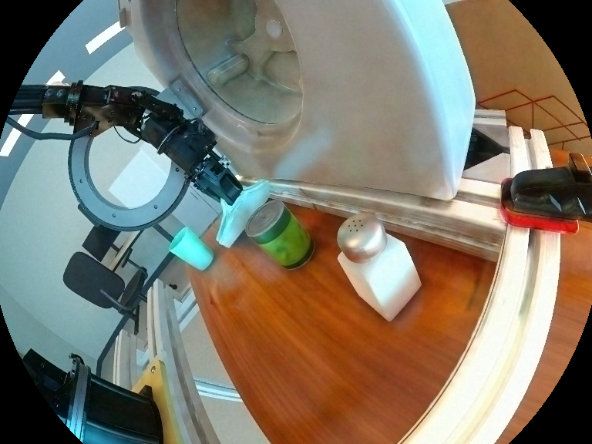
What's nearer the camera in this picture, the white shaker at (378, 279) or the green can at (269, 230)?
That would be the white shaker.
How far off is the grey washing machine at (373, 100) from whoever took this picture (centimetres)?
About 9.6 centimeters.
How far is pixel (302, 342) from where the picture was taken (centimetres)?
Maybe 15.1 centimeters.
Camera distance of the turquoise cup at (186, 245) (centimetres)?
Close to 29.2 centimeters.
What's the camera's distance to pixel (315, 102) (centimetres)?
I'd estimate 12.6 centimeters.
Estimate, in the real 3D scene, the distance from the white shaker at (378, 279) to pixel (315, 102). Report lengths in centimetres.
About 11.6 centimeters.
